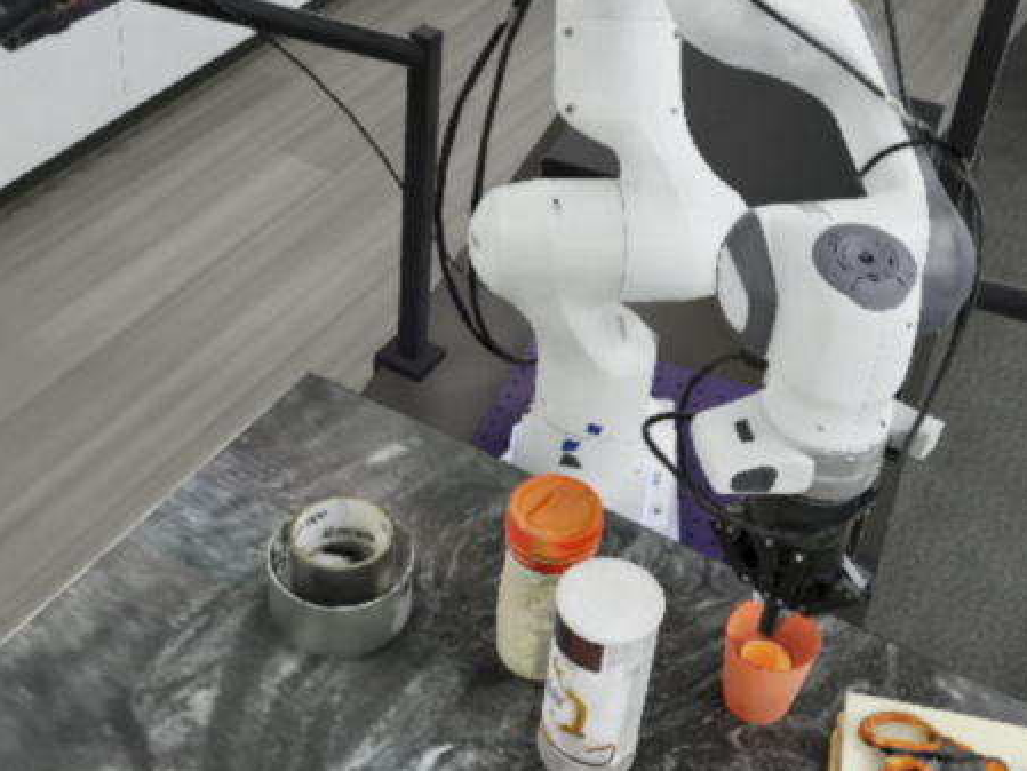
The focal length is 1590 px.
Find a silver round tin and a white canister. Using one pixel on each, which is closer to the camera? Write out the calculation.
Silver round tin: pixel (323, 637), depth ≈ 127.8 cm
White canister: pixel (588, 680), depth ≈ 114.7 cm
Compare the depths: 114.7 < 127.8
Answer: white canister
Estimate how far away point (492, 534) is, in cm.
142.0
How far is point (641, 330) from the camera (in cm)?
149.8
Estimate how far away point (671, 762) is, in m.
1.248
